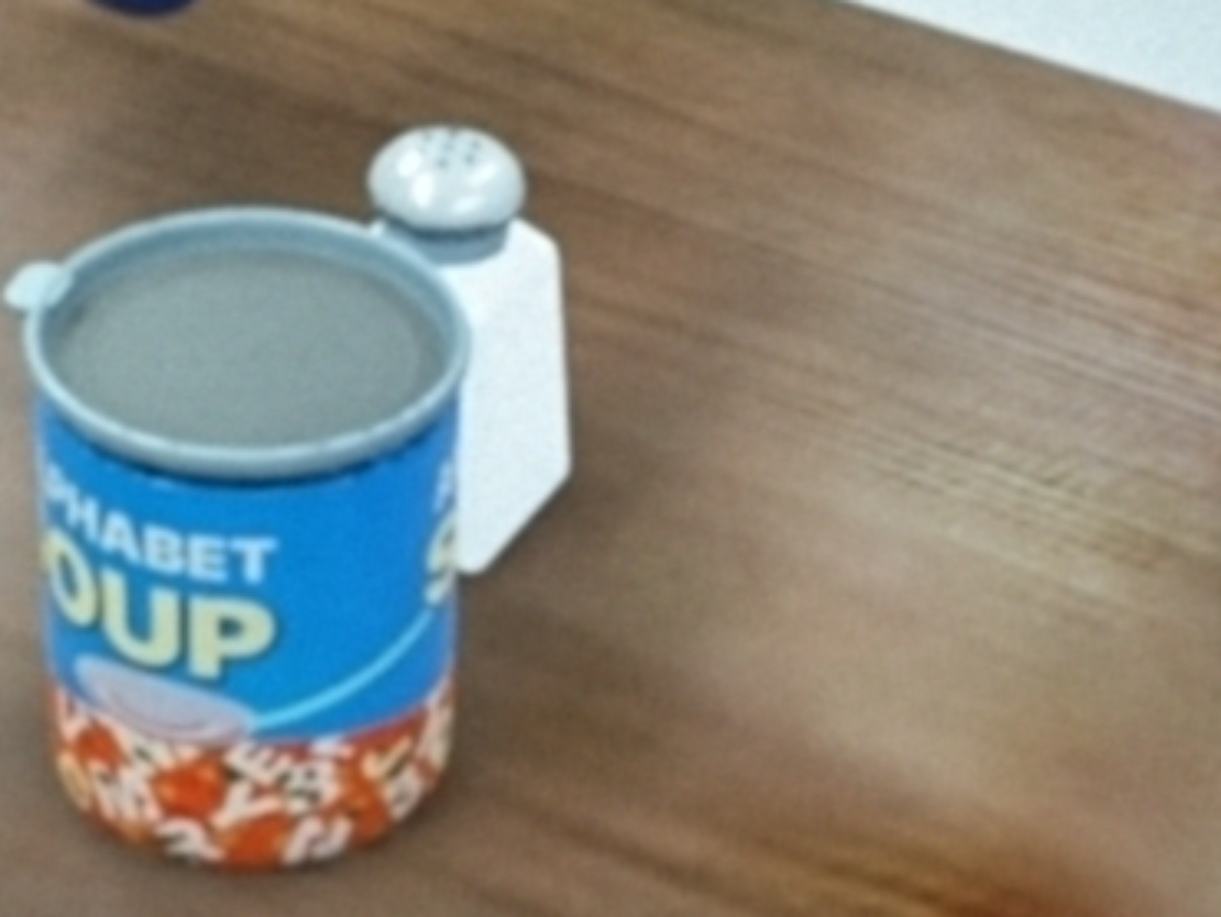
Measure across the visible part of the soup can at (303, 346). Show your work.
True size ≈ 6.7 cm
Edges: (26, 346), (471, 346)
Size in the image = 471 - 26 = 445 px
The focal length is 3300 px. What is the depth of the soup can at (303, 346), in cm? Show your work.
Distance = focal length * true size / size in the image = 3300 * 6.7 / 445 = 49.7 cm
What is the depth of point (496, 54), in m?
0.752
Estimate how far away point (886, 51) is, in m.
0.773
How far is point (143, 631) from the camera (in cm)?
50.4
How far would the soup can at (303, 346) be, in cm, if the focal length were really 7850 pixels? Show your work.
Distance = focal length * true size / size in the image = 7850 * 6.7 / 445 = 118.2 cm
